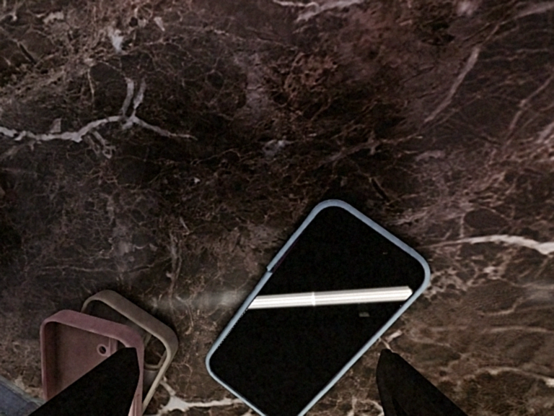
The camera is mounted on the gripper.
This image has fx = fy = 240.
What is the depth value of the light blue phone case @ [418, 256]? 13 centimeters
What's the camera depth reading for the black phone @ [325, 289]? 14 centimeters
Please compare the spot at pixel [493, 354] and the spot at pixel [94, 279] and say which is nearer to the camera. The spot at pixel [493, 354]
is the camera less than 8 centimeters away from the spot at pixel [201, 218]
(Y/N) N
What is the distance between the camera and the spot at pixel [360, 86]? 13 centimeters
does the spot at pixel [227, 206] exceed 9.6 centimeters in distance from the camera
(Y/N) Y
